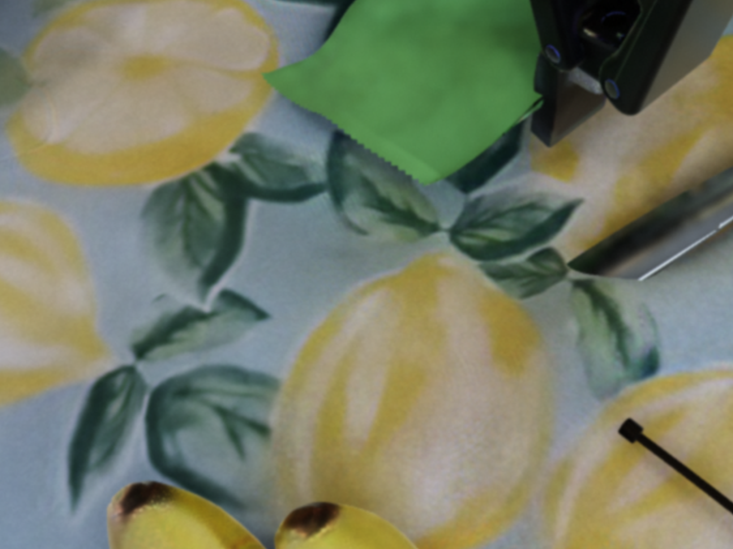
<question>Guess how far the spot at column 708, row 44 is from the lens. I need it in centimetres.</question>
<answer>25.6</answer>
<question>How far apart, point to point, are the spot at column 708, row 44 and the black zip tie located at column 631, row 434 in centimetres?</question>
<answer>9.9</answer>
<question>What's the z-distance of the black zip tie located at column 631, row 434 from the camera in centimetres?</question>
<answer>29.1</answer>
